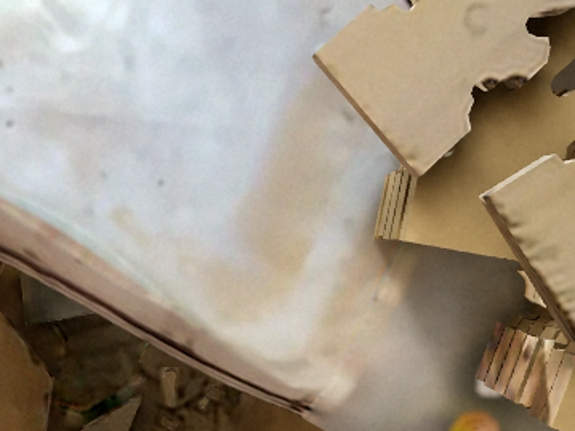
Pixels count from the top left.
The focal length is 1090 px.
If you measured from the camera, would the point at (514, 209) or the point at (24, 294) be closer?
point at (514, 209)
Where along the depth axis is the point at (526, 127), counting from the camera (cm)? Just the number.
46
Tell me the distance from the camera to the point at (415, 205). Measure in cm. Just the number.
46
The point at (16, 338) — depth (cm)? Just the number.
68
Tell me the distance from the camera to the point at (551, 140). Measure in cm. Just the number.
46
